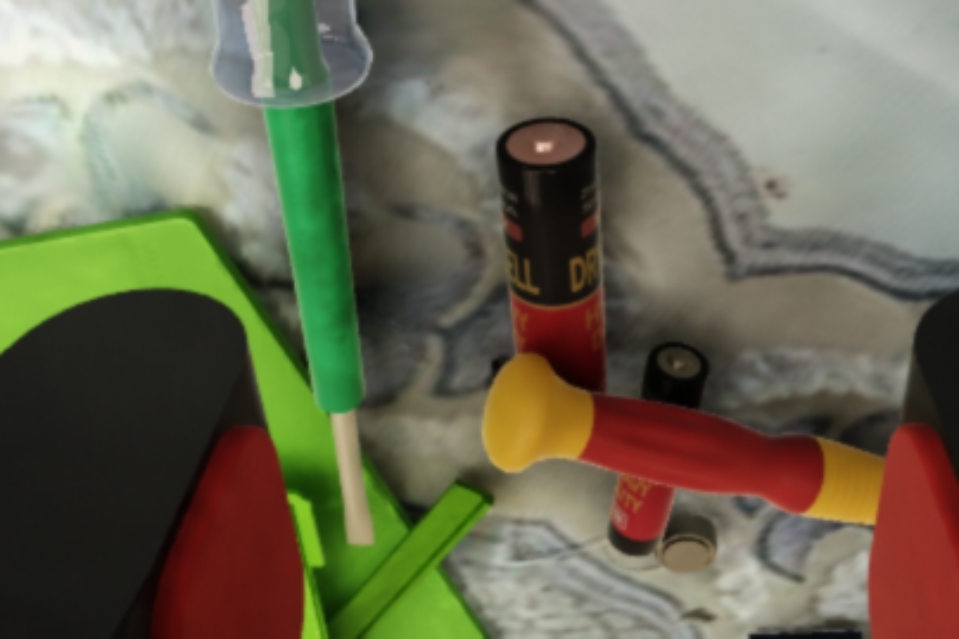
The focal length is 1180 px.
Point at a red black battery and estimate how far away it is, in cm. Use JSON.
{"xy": [554, 324], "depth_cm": 17.2}
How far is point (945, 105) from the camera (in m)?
0.167
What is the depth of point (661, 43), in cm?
16.2
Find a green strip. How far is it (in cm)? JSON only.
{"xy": [366, 609], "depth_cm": 22.4}
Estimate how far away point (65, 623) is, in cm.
9.4
